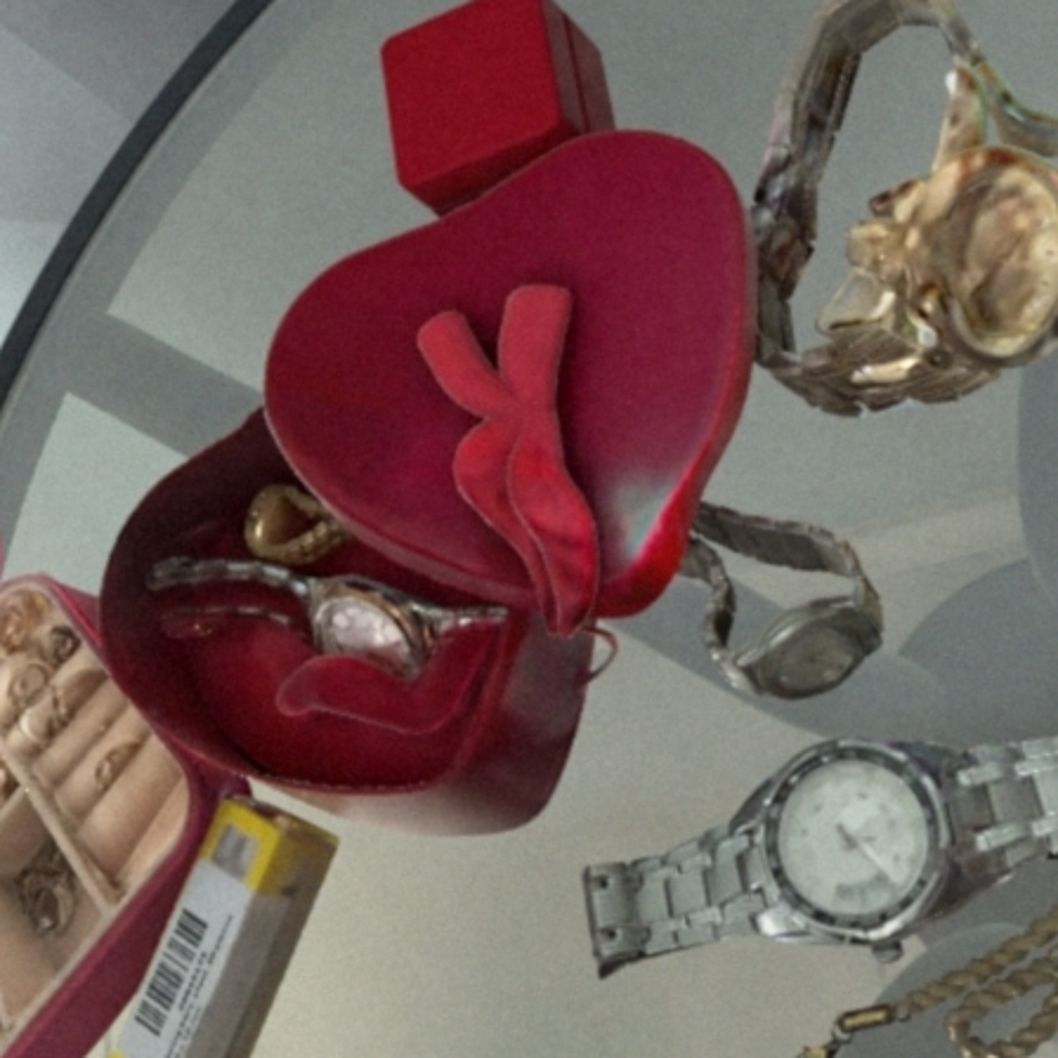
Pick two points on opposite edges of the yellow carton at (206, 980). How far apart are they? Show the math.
Physical size ≈ 3.3 cm
Edges: (153, 958), (271, 1008)
Apparent size = √((271 − 153)² + (1008 − 958)²) = 128 px
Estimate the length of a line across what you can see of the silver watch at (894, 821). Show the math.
Physical size ≈ 4.2 cm
Edges: (885, 742), (907, 937)
Apparent size = √((907 − 885)² + (937 − 742)²) = 196 px
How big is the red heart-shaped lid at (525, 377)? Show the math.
Physical size ≈ 13.0 cm
Edges: (397, 561), (691, 142)
Apparent size = √((691 − 397)² + (561 − 142)²) = 512 px
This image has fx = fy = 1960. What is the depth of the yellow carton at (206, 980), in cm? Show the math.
Distance = focal length × physical size ÷ apparent size = 1960 × 3.3 ÷ 128 = 50.5 cm
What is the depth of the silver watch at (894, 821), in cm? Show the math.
Distance = focal length × physical size ÷ apparent size = 1960 × 4.2 ÷ 196 = 42.0 cm
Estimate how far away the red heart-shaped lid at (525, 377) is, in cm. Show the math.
Distance = focal length × physical size ÷ apparent size = 1960 × 13.0 ÷ 512 = 49.8 cm
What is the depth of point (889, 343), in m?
0.464
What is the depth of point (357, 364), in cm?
50.5
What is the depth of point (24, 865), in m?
0.566
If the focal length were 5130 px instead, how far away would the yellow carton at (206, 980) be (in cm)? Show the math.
Distance = focal length × physical size ÷ apparent size = 5130 × 3.3 ÷ 128 = 132.3 cm
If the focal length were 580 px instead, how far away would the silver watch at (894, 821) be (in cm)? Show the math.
Distance = focal length × physical size ÷ apparent size = 580 × 4.2 ÷ 196 = 12.4 cm
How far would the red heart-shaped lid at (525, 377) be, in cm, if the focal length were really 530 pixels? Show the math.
Distance = focal length × physical size ÷ apparent size = 530 × 13.0 ÷ 512 = 13.5 cm
